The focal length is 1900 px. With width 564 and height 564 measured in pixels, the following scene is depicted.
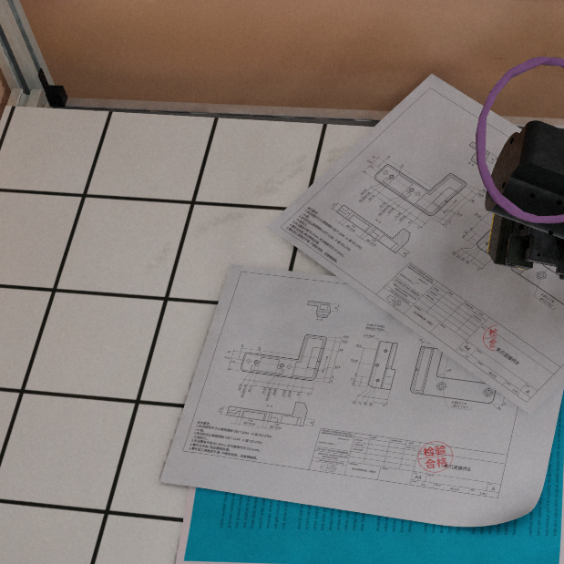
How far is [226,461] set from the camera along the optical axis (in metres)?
1.495

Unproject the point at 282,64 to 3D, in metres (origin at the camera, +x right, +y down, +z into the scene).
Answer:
(0.001, -0.198, 1.723)

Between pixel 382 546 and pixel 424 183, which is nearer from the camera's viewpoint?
pixel 382 546

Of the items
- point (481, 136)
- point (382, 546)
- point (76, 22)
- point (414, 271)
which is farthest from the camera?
point (76, 22)

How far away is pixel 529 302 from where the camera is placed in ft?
5.010

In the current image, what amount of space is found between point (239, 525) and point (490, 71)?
0.481 meters

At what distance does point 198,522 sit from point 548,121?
0.501 metres

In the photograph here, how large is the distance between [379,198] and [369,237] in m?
0.041

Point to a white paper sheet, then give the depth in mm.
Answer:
[363, 422], 1493 mm

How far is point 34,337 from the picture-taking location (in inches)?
62.99

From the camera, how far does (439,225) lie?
1.587 meters

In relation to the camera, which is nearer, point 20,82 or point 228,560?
point 228,560

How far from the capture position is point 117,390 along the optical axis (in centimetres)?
155.6

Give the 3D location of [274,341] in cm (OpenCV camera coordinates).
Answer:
(-0.6, 4.8, 155.1)

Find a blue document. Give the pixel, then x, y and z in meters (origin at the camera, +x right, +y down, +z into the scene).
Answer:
[322, 539], at (0.030, 0.196, 1.446)

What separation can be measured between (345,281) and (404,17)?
243mm

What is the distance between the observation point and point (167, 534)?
4.835 ft

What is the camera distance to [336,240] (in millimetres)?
1597

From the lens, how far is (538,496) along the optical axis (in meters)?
1.426
